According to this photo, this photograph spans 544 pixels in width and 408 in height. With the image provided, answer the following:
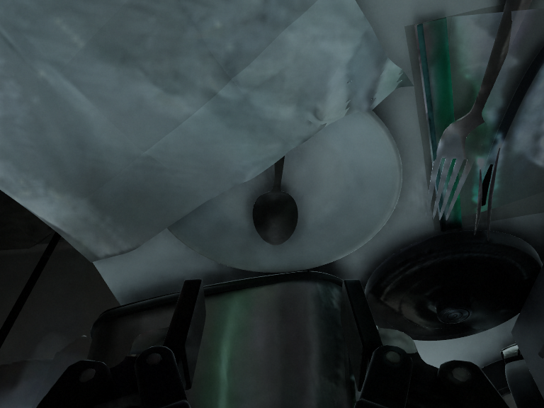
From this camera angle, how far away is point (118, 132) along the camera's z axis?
0.232 metres

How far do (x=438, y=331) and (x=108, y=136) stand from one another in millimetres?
338

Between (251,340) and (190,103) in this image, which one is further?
(251,340)

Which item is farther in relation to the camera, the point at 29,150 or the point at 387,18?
the point at 29,150

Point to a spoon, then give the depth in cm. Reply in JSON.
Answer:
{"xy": [274, 211], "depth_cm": 30.2}

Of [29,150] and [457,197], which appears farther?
[457,197]

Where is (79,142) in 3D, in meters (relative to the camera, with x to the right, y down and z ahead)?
(-0.115, -0.037, 0.240)

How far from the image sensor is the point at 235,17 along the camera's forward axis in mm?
197

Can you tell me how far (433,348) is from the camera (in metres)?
0.447

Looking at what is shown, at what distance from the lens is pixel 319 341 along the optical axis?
0.946 feet

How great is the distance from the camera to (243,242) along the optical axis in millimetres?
319

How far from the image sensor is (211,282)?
1.219ft

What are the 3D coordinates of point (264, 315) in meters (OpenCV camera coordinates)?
(-0.006, 0.086, 0.310)

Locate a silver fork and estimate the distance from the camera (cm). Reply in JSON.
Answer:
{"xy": [458, 134], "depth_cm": 25.9}

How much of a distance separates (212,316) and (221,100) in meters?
0.183

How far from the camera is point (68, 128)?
236 mm

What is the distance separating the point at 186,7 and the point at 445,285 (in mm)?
287

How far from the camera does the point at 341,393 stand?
0.268 meters

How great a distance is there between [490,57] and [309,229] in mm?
164
